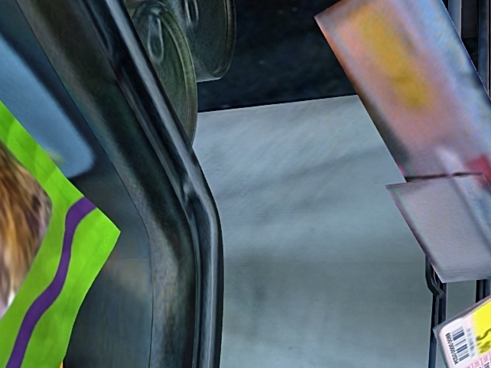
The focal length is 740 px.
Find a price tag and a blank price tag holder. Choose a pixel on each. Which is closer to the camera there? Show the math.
Price tag: pixel (409, 79), depth ≈ 24.9 cm
Blank price tag holder: pixel (477, 248), depth ≈ 31.8 cm
Depths: 24.9 < 31.8
Answer: price tag
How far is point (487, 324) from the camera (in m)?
0.341
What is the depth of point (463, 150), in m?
0.271
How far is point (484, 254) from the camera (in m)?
0.322
